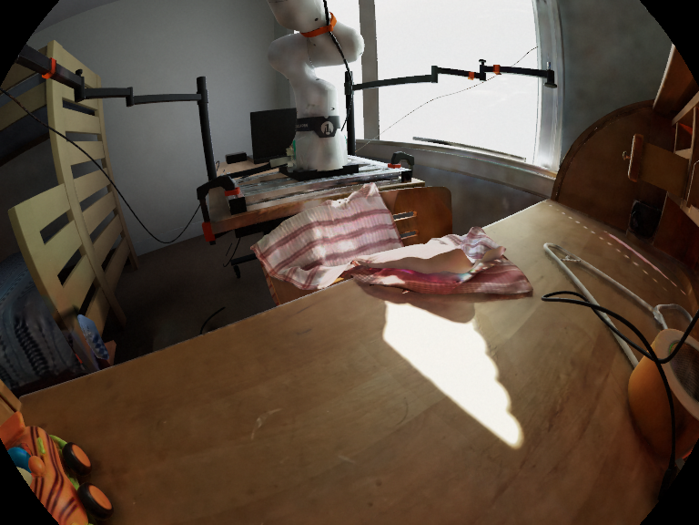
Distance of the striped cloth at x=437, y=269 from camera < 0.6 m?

yes

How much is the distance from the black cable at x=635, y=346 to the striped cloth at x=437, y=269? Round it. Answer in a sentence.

The straight-line distance between the black cable at x=635, y=346 and the striped cloth at x=437, y=269 is 0.22 m.

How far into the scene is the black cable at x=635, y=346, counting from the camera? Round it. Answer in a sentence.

The black cable at x=635, y=346 sits 0.11 m from the camera.

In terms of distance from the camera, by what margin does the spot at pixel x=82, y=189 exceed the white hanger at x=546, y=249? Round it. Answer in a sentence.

The depth of the spot at pixel x=82, y=189 minus the depth of the white hanger at x=546, y=249 comes out to 0.60 m.

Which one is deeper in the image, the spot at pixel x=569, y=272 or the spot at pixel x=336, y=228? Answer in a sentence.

Comparing how far the spot at pixel x=336, y=228 and the spot at pixel x=569, y=272 are from the camera, the farther is the spot at pixel x=336, y=228.

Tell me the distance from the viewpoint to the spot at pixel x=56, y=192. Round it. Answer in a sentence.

The distance between the lens and the spot at pixel x=56, y=192 is 0.67 m.

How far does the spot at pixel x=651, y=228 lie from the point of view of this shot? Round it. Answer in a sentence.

The camera sees the spot at pixel x=651, y=228 at a depth of 0.34 m.

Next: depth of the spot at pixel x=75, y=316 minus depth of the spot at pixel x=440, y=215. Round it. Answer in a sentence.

The distance from the camera to the spot at pixel x=75, y=316 exceeds that to the spot at pixel x=440, y=215 by 0.14 m.

